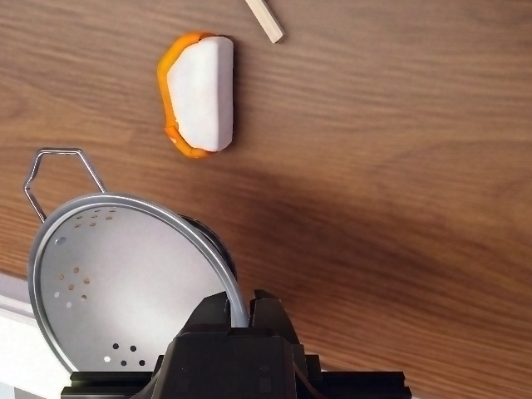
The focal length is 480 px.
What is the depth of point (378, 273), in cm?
24.6
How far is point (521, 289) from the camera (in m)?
0.23
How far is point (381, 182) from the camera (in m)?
0.23
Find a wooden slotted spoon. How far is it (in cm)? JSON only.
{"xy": [264, 13], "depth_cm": 21.9}
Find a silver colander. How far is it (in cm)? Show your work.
Pixel: (133, 253)
Edges: (28, 262), (230, 253)
Size in pixels = √((230 − 28)² + (262 − 253)²) = 202 px
Physical size ≈ 8.0 cm
Depth = focal length × physical size / size in pixels = 480 × 8.0 / 202 = 19.0 cm
